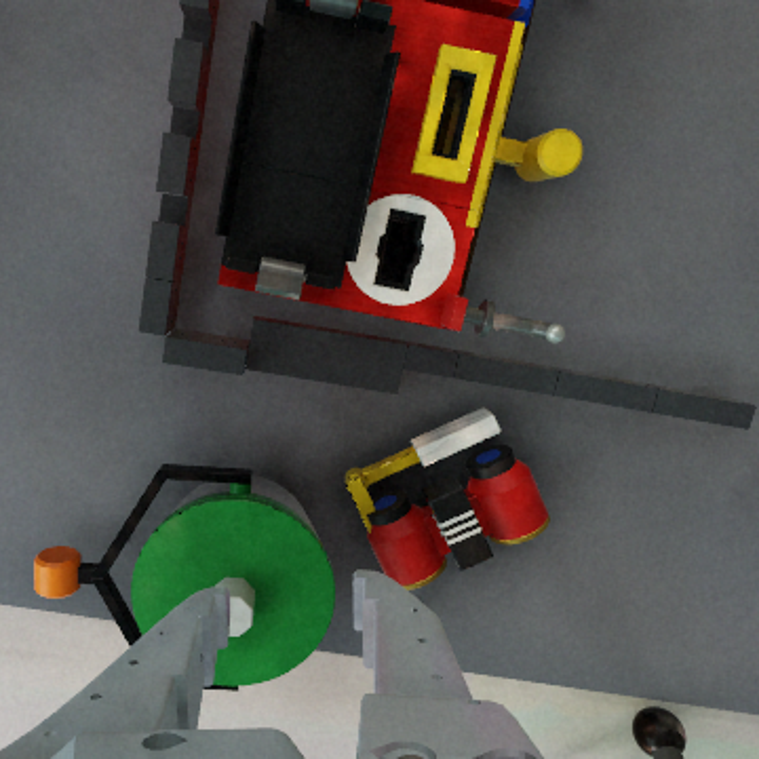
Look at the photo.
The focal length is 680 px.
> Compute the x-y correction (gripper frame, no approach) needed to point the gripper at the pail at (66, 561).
6.8cm to the left, 1.4cm down.
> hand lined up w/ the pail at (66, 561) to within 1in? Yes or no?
No.
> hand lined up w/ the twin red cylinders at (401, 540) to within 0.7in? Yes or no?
No.
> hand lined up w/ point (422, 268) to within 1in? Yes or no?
No.
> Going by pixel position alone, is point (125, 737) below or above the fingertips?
Below.
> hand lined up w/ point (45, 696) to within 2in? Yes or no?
No.
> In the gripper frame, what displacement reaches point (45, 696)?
9.1cm to the left, 8.3cm down, 8.5cm forward.
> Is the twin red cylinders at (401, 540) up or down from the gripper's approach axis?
Down.
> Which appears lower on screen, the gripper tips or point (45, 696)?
Point (45, 696).
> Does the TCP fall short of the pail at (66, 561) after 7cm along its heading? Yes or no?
No.
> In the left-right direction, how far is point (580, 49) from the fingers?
8.2cm to the right.
